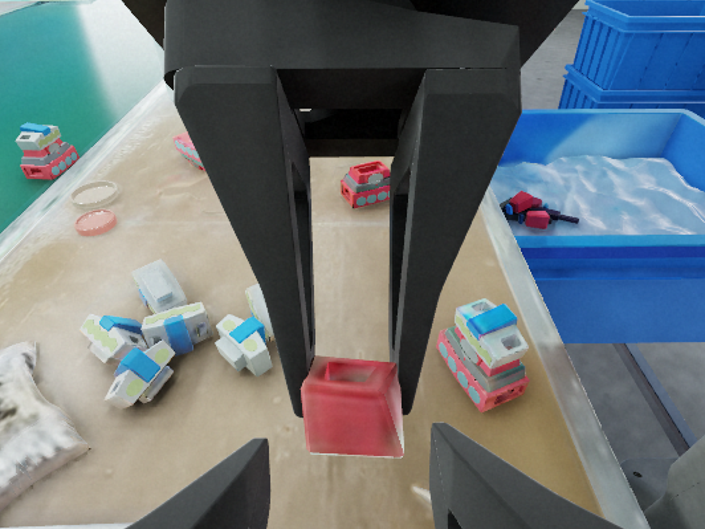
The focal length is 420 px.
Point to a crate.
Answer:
(689, 273)

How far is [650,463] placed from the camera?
1.947 ft

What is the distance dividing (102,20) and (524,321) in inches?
47.24

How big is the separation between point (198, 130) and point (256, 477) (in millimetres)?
62

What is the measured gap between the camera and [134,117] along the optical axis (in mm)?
536

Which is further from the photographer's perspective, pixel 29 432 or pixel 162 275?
pixel 162 275

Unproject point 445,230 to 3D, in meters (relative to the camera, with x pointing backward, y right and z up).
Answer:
(-0.087, 0.020, 0.007)

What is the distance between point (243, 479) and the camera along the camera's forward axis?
6.1cm

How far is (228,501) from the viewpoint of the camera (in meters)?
0.056

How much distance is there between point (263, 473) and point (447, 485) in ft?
0.105

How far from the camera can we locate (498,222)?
365 mm

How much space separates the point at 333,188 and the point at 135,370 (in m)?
0.244

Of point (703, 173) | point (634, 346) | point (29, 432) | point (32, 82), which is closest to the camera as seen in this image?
point (29, 432)

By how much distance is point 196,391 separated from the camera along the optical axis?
0.798 ft

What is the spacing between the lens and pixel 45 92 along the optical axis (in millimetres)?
623

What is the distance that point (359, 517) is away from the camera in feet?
0.644

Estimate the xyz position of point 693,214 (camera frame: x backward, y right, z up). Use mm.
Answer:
(-712, 588, 88)

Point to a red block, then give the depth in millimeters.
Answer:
(357, 414), 91 millimeters

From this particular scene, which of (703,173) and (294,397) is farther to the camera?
(703,173)
